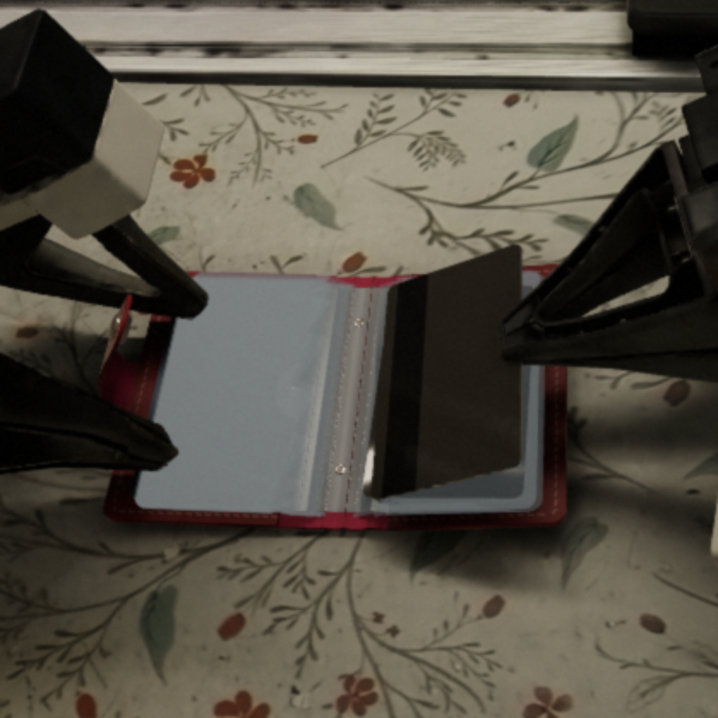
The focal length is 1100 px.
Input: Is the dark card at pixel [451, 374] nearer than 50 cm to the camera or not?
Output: Yes
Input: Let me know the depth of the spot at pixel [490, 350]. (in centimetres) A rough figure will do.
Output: About 35 cm from the camera.
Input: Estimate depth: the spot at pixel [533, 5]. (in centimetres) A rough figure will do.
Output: Somewhere near 51 cm.
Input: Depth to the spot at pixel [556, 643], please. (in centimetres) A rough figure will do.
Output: Looks like 34 cm.
